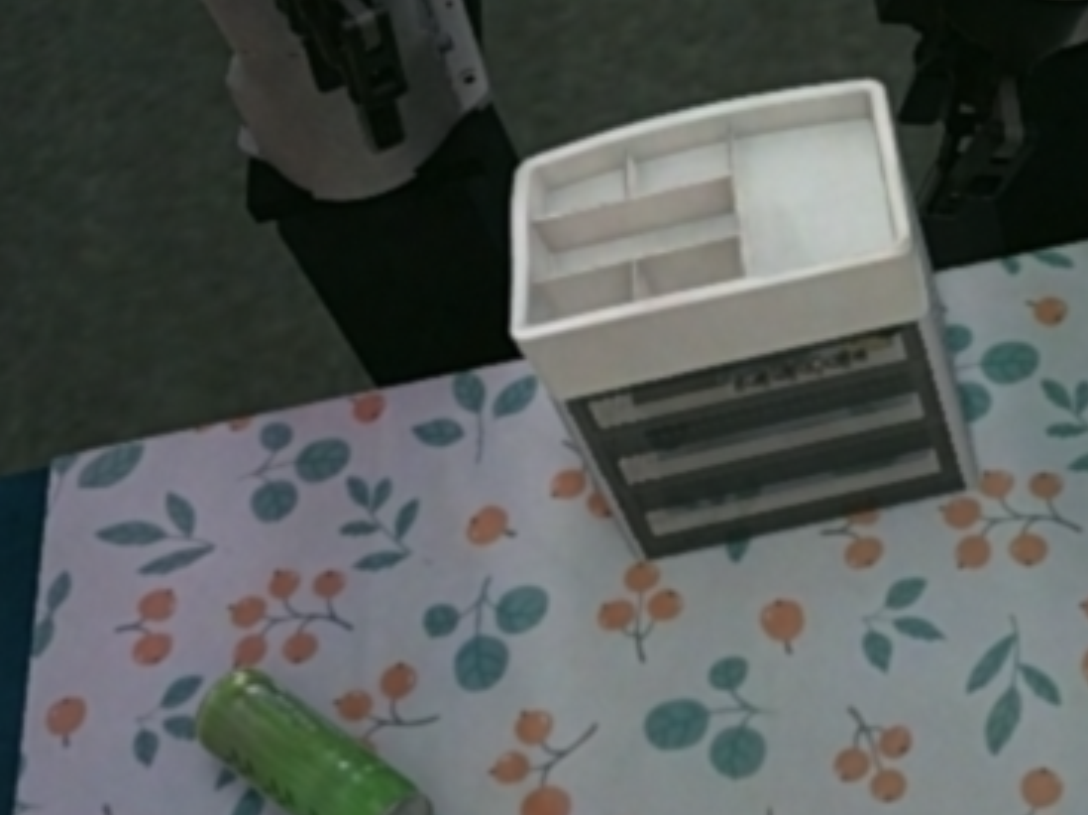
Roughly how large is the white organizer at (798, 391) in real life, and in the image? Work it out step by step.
Actual span ≈ 26.5 cm
Opposite edges: (680, 113), (774, 531)
Span in pixels = √((774 − 680)² + (531 − 113)²) = 428 px
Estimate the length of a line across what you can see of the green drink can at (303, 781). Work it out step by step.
Actual span ≈ 5.4 cm
Opposite edges: (282, 810), (341, 731)
Span in pixels = √((341 − 282)² + (810 − 731)²) = 99 px
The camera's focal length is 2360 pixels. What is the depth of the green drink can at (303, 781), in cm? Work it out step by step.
Distance from the camera = focal length × actual span / span in pixels = 2360 × 5.4 / 99 = 128.7 cm
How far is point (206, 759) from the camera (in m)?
1.420
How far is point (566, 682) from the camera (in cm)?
140.5
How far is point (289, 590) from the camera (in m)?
1.483
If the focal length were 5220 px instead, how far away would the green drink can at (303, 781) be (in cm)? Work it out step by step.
Distance from the camera = focal length × actual span / span in pixels = 5220 × 5.4 / 99 = 284.7 cm
